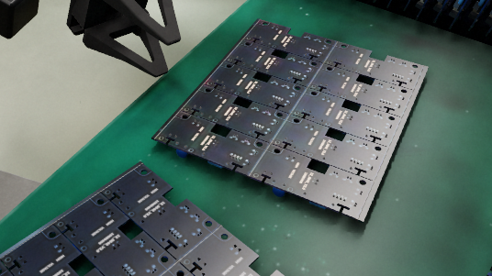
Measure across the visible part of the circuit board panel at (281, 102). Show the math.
Physical size ≈ 16.9 cm
Opposite edges: (209, 73), (394, 148)
Apparent size = √((394 − 209)² + (148 − 73)²) = 200 px
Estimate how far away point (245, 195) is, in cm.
43.5
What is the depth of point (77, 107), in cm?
162.2
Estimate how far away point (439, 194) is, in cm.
43.5
